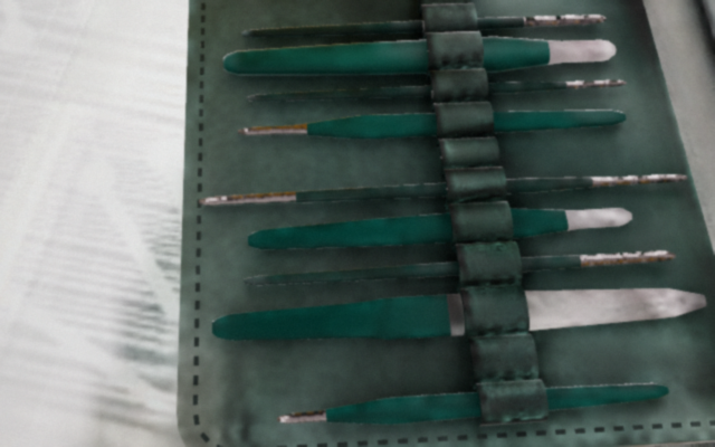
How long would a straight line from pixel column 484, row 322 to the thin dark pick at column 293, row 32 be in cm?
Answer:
Roughly 8.0 cm in a straight line.
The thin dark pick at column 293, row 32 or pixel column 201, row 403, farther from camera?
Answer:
My answer is the thin dark pick at column 293, row 32.
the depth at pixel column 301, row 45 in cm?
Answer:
The depth is 17.5 cm.
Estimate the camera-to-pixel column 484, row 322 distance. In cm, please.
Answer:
Maybe 14.5 cm.
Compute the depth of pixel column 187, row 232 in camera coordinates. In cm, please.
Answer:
Roughly 15.5 cm from the viewpoint.
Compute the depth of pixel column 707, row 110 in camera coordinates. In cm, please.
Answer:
About 17.4 cm.
